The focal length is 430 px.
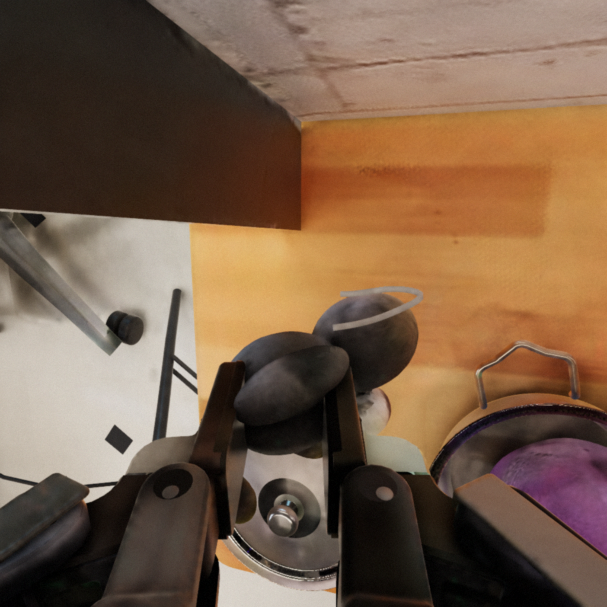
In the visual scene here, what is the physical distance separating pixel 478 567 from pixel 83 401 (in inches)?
44.11

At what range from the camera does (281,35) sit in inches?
4.20

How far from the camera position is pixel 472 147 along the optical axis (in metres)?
0.181

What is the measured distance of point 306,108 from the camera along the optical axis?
6.88 inches

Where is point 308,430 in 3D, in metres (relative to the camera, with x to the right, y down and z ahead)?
(0.001, 0.031, 0.107)

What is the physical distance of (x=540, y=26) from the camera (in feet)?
0.330

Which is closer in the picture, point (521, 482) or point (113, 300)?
point (521, 482)

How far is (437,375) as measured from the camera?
0.203 metres

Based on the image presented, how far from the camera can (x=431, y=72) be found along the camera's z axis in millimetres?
132

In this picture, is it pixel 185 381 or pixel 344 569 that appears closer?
pixel 344 569

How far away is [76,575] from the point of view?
6.6 cm

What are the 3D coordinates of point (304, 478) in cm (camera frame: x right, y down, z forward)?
(0.0, 9.2, 22.8)

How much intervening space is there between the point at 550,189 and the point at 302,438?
0.477 ft

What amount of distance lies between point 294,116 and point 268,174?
0.138 feet

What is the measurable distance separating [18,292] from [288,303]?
1038 millimetres

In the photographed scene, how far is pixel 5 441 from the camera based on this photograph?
44.31 inches

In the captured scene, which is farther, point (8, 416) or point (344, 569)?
point (8, 416)
